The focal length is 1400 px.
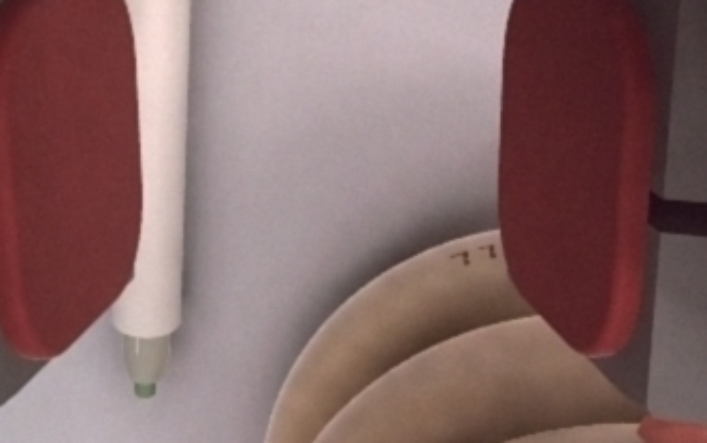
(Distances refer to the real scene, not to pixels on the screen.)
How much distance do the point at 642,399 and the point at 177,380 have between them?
0.171 meters

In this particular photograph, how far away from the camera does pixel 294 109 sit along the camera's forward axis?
25.0 centimetres

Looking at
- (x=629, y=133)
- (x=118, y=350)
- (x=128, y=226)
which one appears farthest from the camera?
(x=118, y=350)

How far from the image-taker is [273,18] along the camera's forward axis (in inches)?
9.54

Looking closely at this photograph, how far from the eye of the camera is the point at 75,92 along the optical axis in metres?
0.120

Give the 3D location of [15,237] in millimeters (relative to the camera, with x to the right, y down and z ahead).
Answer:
(-26, 1, 110)

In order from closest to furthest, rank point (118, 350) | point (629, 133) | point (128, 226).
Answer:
point (629, 133) → point (128, 226) → point (118, 350)

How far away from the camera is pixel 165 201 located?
9.59 inches

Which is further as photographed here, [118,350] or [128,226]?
[118,350]

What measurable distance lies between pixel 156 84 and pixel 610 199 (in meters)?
0.135

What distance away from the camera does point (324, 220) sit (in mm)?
260

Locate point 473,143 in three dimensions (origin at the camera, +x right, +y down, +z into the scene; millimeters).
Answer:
(22, -14, 254)

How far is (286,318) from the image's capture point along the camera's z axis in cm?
26.8

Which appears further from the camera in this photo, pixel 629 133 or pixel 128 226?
pixel 128 226

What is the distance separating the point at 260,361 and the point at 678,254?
6.74 inches

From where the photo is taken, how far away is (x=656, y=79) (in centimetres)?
10.8

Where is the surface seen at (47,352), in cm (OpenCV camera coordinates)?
(-2.6, 1.1, 11.7)

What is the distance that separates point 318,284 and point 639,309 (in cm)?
15.5

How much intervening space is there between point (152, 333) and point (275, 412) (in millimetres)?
27

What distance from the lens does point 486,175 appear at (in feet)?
0.844

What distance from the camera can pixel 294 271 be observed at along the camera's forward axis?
264mm

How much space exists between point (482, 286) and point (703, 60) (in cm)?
13.5
